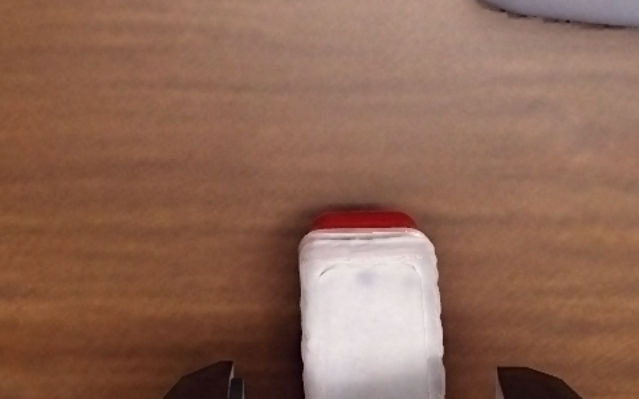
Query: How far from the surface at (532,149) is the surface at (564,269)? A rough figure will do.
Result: approx. 3 centimeters
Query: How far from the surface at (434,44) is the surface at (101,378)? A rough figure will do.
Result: approx. 11 centimeters
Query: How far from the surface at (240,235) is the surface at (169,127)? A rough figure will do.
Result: approx. 3 centimeters
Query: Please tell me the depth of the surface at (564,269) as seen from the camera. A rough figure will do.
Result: approx. 21 centimeters
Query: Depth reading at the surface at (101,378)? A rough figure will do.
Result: approx. 22 centimeters
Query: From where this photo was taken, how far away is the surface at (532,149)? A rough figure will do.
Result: approx. 20 centimeters
